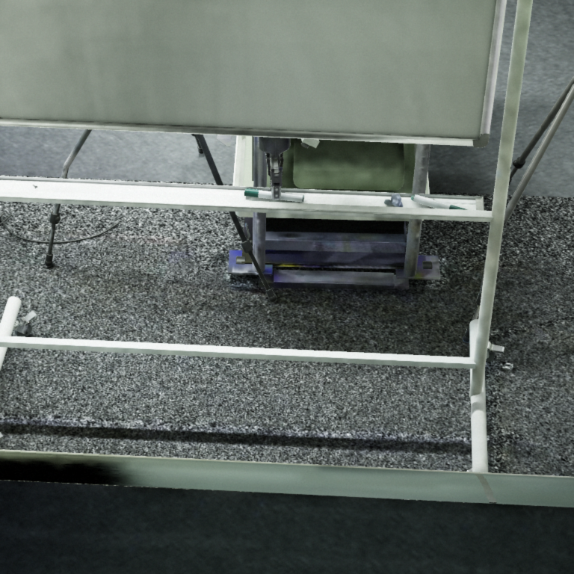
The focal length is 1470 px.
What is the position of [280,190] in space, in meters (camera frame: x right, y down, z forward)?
(-0.015, -0.227, 3.452)

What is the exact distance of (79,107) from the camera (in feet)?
10.81

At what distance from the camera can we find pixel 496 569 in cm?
350.7

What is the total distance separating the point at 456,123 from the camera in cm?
326.7

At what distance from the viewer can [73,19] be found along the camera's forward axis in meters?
3.13

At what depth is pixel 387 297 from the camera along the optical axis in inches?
166.43

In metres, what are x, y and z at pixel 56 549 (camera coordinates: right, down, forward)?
(-0.555, 0.632, 3.544)

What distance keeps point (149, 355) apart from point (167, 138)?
1.01 meters

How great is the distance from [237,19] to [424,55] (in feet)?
1.33

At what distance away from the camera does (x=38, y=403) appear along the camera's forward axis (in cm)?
390.6

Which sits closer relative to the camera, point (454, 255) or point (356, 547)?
point (356, 547)

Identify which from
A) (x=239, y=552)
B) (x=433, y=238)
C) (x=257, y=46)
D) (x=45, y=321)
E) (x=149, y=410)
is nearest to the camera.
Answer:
(x=257, y=46)

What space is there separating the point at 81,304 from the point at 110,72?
112.1 centimetres

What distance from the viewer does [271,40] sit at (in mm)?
3141

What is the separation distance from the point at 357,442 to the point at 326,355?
0.25 meters

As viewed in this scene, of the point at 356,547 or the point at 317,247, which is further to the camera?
the point at 317,247

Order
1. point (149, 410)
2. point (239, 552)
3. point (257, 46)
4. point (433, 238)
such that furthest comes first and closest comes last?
point (433, 238) > point (149, 410) > point (239, 552) > point (257, 46)

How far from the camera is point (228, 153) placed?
473.9 cm

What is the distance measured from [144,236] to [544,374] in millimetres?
1266

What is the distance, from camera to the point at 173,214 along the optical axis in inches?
177.26

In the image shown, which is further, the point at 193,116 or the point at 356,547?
the point at 356,547

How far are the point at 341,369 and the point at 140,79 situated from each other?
113.1 cm

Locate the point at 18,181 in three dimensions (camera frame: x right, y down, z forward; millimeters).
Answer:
(-645, -254, 3536)
